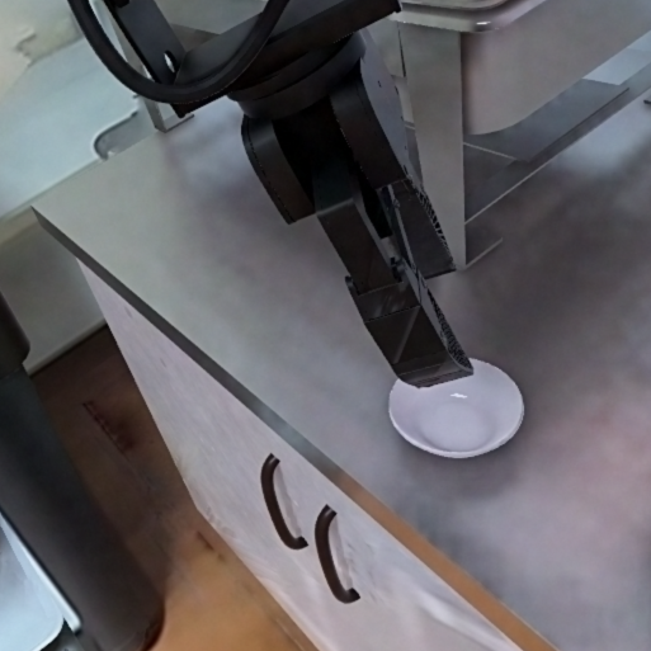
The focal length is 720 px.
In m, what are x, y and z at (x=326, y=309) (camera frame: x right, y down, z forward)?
(-0.005, -0.014, 0.537)

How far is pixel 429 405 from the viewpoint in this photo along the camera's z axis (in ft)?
1.494

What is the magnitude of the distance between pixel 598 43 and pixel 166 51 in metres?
0.308

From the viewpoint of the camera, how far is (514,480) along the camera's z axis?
0.418 metres

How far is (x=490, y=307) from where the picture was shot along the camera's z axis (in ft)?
1.686

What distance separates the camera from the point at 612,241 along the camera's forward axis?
54.3 cm

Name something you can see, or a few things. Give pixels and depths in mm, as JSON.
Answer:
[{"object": "steel chafing dish", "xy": [543, 29], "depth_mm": 435}]

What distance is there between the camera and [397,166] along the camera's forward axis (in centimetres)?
28.5

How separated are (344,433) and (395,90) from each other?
21.1cm

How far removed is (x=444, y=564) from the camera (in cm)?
39.7

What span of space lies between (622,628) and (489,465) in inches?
3.81

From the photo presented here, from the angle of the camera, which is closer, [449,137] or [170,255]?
[449,137]

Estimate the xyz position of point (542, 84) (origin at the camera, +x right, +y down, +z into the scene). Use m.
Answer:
(0.125, -0.148, 0.462)

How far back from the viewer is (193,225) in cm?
64.7

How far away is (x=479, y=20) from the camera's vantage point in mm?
378

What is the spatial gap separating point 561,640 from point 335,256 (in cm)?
31.0

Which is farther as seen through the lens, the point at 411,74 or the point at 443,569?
the point at 411,74

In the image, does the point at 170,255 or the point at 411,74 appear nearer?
the point at 411,74
